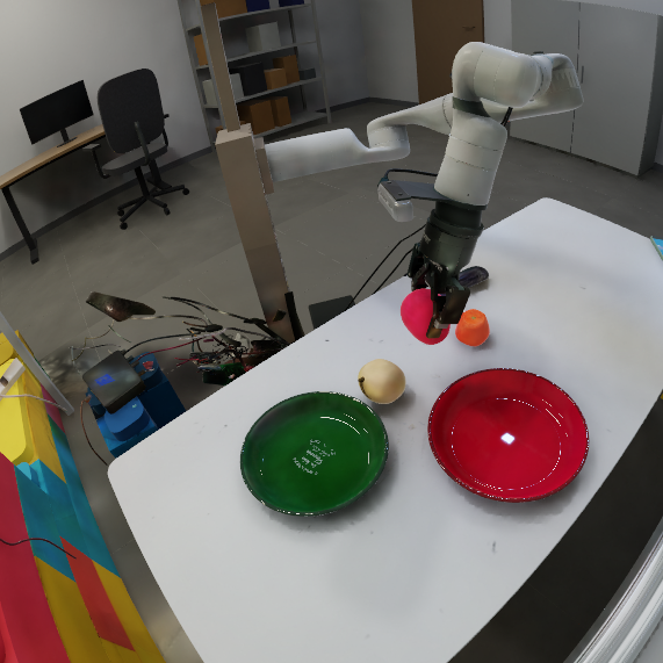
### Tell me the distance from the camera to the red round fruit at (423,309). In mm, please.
roughly 632 mm

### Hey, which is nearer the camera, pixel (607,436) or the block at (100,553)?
pixel (607,436)

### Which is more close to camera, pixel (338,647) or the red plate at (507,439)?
pixel (338,647)

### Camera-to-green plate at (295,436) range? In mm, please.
roughly 693 mm

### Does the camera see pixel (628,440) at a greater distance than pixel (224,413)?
nope

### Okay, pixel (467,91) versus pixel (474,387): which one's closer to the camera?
pixel (467,91)

